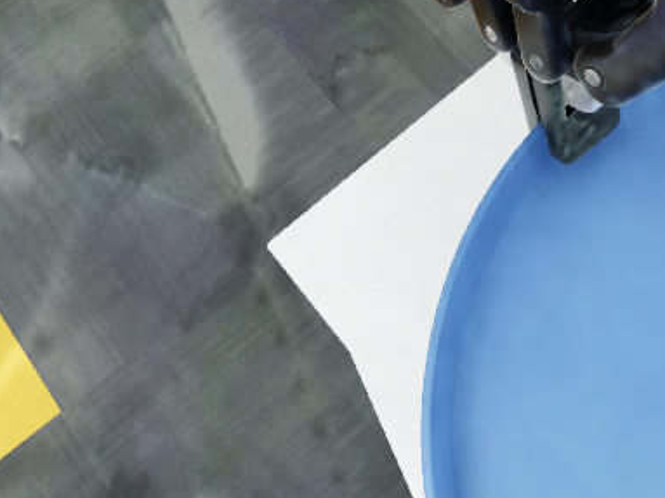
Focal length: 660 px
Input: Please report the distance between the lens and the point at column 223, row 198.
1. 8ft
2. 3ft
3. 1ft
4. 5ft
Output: 4
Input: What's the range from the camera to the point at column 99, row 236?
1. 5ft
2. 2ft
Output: 1
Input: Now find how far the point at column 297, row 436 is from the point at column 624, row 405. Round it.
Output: 4ft
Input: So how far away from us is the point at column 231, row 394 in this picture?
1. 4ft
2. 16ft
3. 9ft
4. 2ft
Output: 1
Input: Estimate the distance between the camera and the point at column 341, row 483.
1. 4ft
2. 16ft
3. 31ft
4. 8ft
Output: 1
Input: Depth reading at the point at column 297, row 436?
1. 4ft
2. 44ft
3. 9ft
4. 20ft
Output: 1
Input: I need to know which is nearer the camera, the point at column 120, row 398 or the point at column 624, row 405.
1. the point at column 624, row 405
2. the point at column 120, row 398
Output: 1
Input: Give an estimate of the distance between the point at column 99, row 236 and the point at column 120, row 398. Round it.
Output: 1ft
